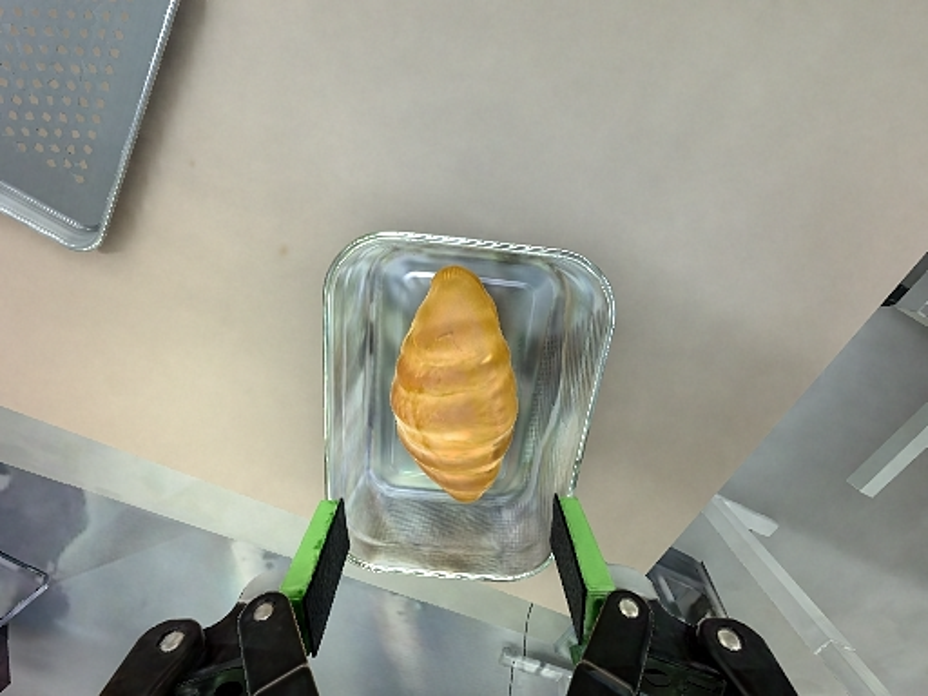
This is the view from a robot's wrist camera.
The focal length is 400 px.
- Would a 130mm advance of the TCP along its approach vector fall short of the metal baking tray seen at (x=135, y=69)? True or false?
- False
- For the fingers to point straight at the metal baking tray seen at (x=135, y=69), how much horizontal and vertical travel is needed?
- 151mm left; 170mm up
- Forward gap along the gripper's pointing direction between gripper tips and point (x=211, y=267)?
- 101mm
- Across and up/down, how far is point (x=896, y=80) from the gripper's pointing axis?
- 215mm right; 166mm up
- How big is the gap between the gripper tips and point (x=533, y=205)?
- 154mm
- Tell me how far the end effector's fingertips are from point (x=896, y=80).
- 289mm
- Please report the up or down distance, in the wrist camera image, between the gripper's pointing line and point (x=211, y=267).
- 76mm up
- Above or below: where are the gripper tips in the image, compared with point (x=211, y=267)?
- Below
